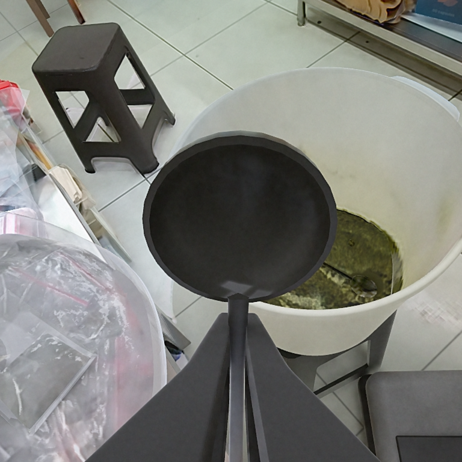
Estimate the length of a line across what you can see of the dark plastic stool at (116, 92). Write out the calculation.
Real size: about 40.1 cm
Endpoints: (62, 126), (148, 74)
Size in the image = sqrt((148 - 62)^2 + (126 - 74)^2) = 100 px
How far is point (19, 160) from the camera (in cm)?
56.2
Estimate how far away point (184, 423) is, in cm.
5.9
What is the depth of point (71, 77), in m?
1.28
